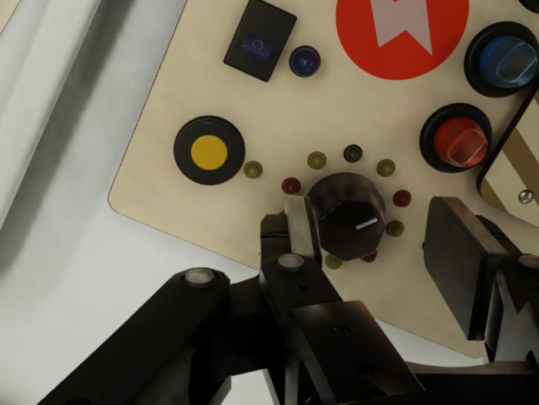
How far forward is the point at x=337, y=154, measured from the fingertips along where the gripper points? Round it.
3 centimeters ahead.
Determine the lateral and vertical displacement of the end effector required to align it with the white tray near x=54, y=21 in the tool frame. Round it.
It's 9 centimeters left and 5 centimeters up in the gripper's frame.
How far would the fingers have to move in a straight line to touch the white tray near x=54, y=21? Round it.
Roughly 11 centimeters.
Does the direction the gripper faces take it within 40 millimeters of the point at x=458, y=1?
No
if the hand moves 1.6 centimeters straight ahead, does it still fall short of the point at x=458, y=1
Yes
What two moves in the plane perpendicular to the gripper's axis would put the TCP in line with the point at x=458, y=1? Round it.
To line the gripper up with the point at x=458, y=1 in its own frame, it should move 3 centimeters right and 6 centimeters up.
